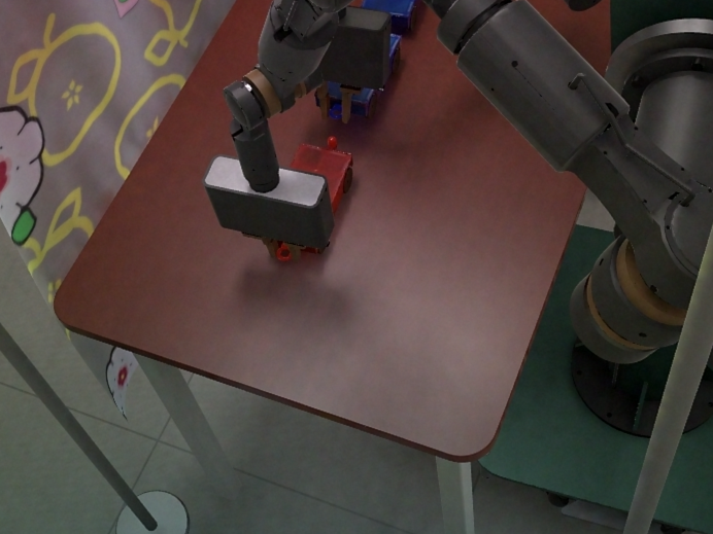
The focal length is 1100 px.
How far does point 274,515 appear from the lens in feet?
6.622

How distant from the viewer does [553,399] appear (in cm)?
180.7

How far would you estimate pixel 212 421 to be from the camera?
2.134 meters

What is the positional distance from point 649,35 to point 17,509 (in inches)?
62.57

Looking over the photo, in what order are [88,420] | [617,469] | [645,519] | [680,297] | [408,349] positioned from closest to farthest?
[680,297] < [645,519] < [408,349] < [617,469] < [88,420]

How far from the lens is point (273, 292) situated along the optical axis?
1.400 meters

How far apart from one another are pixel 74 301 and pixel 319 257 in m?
0.323

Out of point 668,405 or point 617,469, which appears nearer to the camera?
point 668,405

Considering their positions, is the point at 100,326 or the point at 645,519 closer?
the point at 645,519

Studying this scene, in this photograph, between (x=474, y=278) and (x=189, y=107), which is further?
(x=189, y=107)

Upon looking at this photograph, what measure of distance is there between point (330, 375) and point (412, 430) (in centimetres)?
12.4

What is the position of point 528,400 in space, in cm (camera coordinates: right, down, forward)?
(28.1, 21.9, 181.1)

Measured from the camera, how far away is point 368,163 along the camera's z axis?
1493 mm

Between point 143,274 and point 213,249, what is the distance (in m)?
0.096

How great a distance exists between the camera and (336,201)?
142.7cm

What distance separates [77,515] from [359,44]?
45.20 inches

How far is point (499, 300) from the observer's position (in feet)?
4.455

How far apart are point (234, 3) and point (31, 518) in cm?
104.7

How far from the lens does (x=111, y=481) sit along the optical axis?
180.4cm

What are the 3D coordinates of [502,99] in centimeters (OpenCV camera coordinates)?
(11.1, -12.7, 83.9)

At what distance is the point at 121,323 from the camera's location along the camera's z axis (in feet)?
4.594

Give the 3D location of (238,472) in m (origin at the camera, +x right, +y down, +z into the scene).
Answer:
(-0.222, 0.387, 2.071)

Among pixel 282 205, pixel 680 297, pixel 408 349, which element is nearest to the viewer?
pixel 680 297
